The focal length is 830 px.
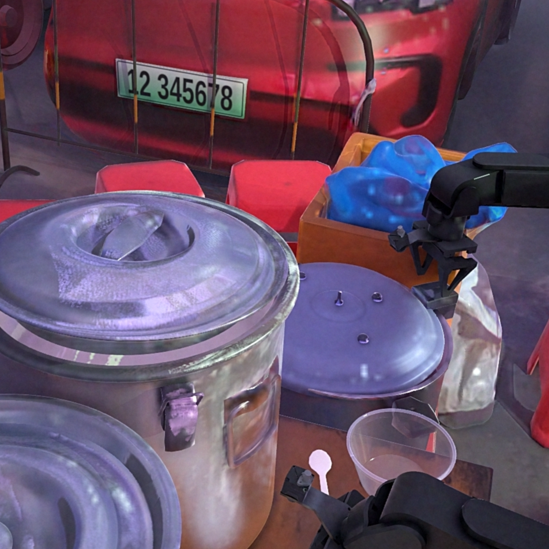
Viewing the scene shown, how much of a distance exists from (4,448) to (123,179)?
178.1cm

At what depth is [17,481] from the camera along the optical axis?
2.268 feet

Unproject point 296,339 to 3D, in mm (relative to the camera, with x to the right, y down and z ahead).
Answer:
(33, 100, 1271)

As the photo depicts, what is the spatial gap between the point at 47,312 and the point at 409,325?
731 millimetres

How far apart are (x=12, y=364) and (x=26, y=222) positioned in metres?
0.15

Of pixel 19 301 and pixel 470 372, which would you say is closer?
pixel 19 301

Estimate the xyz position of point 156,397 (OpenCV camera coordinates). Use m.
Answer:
(-0.109, 0.114, 0.767)

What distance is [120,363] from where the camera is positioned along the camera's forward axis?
113.0 cm

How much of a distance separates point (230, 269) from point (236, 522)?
31.6 centimetres

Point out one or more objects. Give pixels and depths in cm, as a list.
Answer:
- white plastic spoon (321, 458): 111.7 cm
- metal lid (205, 274): 77.4 cm

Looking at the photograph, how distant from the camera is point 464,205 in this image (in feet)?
4.26

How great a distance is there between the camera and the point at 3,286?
2.472 feet

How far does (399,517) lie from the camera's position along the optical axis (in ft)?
2.53

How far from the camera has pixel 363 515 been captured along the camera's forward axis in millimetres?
809

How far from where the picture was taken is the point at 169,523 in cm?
63.8

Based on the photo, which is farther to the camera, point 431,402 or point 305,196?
point 305,196

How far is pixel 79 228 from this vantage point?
2.750 feet
